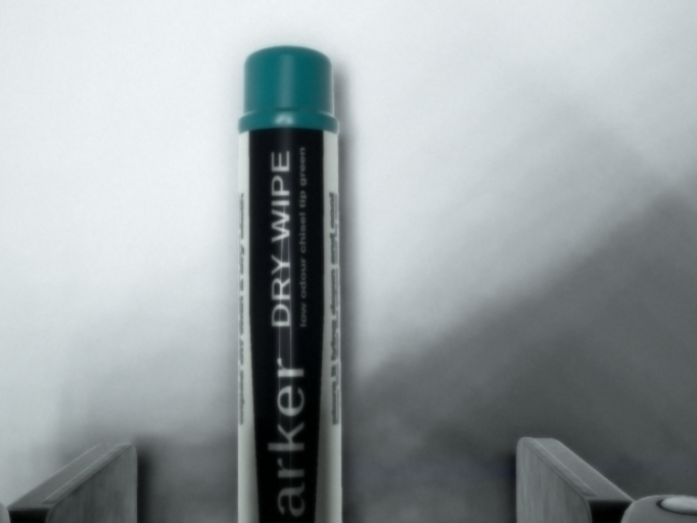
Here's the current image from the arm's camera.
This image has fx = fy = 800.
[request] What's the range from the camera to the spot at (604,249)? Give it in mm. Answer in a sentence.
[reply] The spot at (604,249) sits about 135 millimetres away.
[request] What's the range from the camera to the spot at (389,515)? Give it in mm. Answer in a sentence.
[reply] The spot at (389,515) sits about 134 millimetres away.
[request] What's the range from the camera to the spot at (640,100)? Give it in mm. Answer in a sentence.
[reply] The spot at (640,100) sits about 135 millimetres away.
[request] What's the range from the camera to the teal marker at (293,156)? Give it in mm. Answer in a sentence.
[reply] The teal marker at (293,156) sits about 118 millimetres away.
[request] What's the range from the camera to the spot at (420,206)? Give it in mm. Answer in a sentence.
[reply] The spot at (420,206) sits about 135 millimetres away.
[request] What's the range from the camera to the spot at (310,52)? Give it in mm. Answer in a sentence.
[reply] The spot at (310,52) sits about 121 millimetres away.
